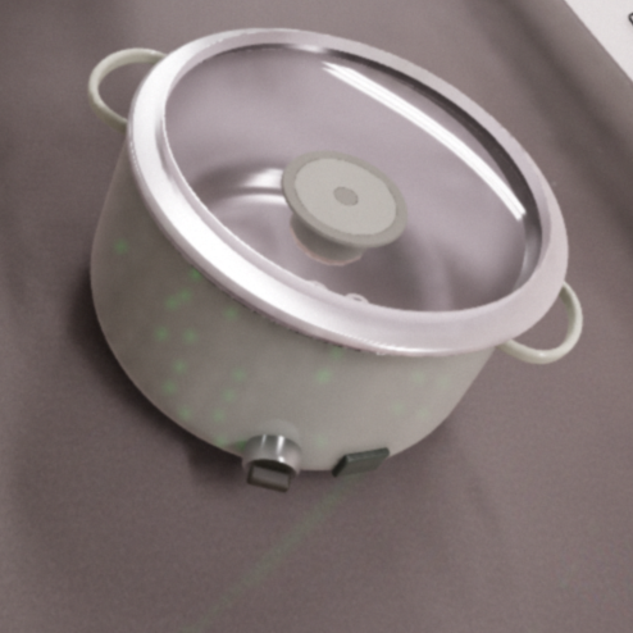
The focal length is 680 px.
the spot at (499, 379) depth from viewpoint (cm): 49.2
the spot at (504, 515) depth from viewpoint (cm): 42.8
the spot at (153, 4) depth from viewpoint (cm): 62.5
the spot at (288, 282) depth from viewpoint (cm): 28.1
